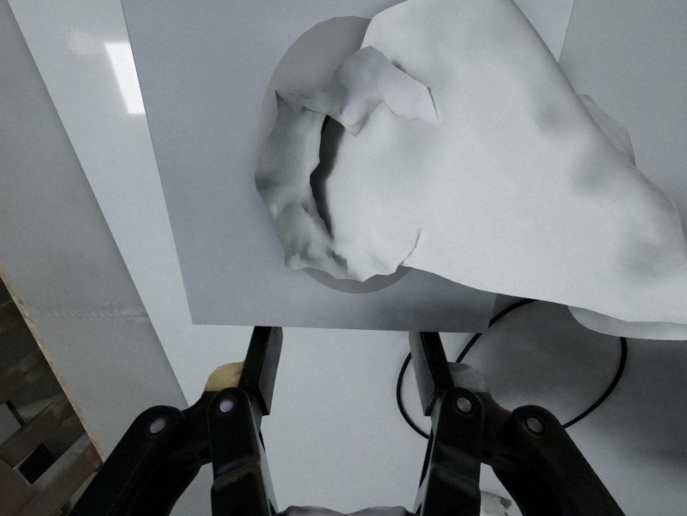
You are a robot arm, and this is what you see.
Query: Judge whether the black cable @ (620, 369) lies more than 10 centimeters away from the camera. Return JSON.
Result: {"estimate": true}
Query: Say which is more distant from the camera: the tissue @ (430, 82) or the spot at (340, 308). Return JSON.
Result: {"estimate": "spot at (340, 308)"}
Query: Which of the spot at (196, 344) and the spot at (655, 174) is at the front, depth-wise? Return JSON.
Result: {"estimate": "spot at (655, 174)"}
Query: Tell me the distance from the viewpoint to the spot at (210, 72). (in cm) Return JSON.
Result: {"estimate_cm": 7.8}
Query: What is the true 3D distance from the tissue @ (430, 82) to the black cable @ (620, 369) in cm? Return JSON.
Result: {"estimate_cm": 36.1}
